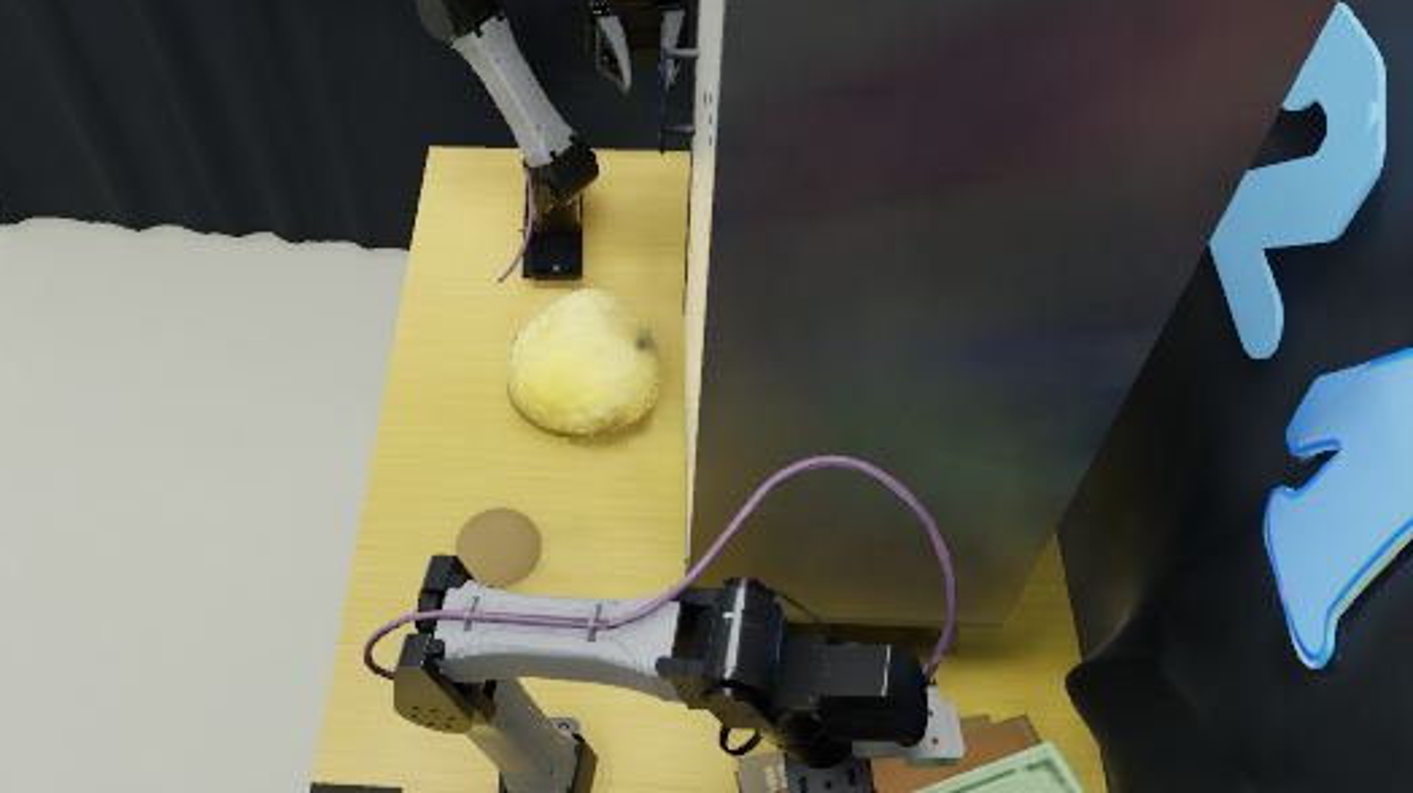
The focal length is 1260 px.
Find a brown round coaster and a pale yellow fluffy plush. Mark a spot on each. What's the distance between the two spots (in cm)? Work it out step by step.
Brown round coaster: pixel (505, 535), depth ≈ 148.7 cm
Pale yellow fluffy plush: pixel (591, 378), depth ≈ 148.7 cm
Difference across the image ≈ 21.1 cm
Depth difference = 148.7 - 148.7 = 0.0 cm
Straight-line distance = √(difference across the image² + depth difference²) = √(21.1² + 0.0²) = 21.1 cm
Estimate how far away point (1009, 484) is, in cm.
104.6
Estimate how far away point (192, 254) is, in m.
2.81
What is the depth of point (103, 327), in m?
2.70
